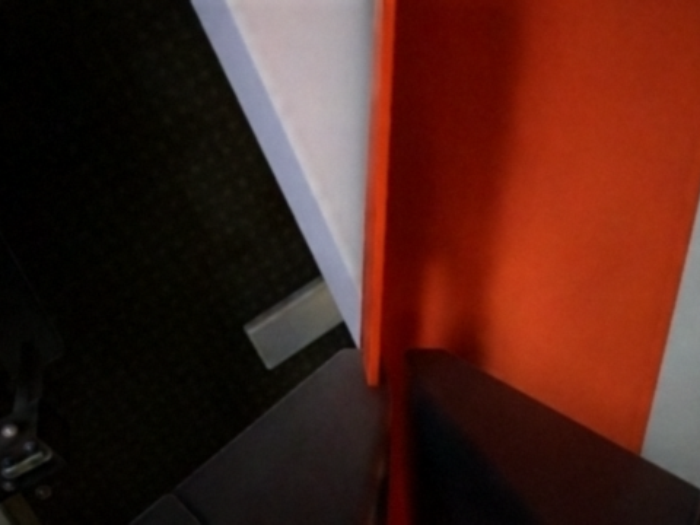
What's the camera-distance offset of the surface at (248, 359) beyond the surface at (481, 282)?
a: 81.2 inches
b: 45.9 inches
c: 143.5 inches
b
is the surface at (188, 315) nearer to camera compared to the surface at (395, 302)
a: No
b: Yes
a
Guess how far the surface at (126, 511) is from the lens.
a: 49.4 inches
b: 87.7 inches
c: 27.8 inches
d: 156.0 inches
a
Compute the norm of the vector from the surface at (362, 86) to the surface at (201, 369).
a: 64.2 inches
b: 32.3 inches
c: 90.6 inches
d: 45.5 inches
d
